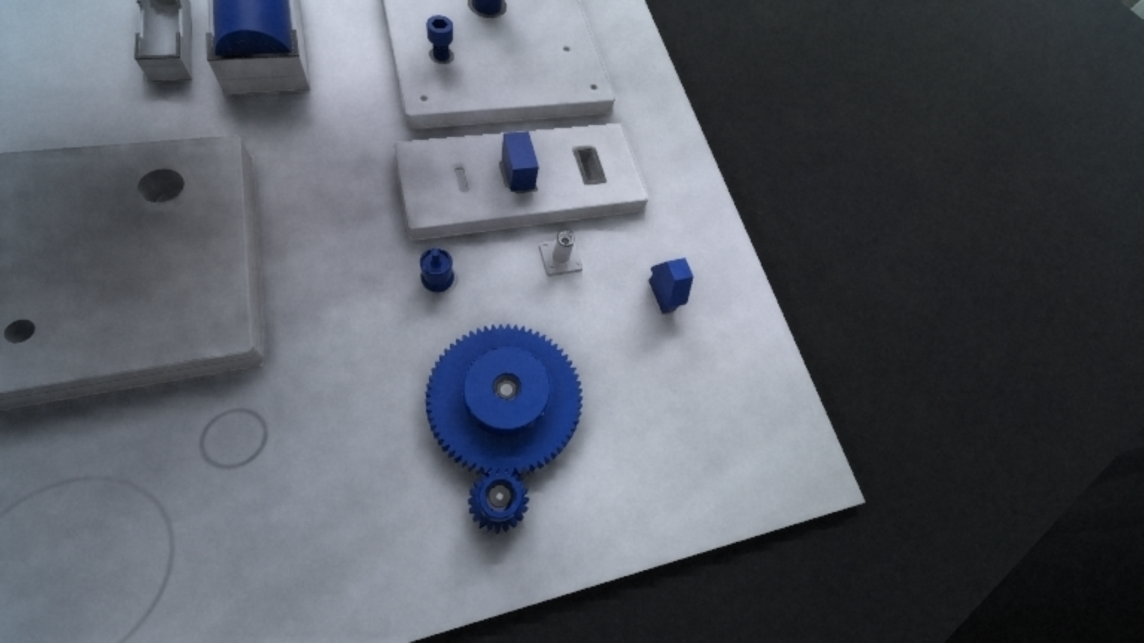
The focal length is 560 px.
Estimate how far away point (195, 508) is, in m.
0.199
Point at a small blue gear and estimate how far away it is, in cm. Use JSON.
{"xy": [483, 509], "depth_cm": 19.6}
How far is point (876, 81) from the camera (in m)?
0.373
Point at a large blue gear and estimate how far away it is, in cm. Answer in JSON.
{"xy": [472, 399], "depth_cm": 21.1}
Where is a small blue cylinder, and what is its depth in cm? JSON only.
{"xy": [431, 265], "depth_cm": 23.9}
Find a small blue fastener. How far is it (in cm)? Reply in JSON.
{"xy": [435, 34], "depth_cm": 27.8}
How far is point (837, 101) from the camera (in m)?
0.358
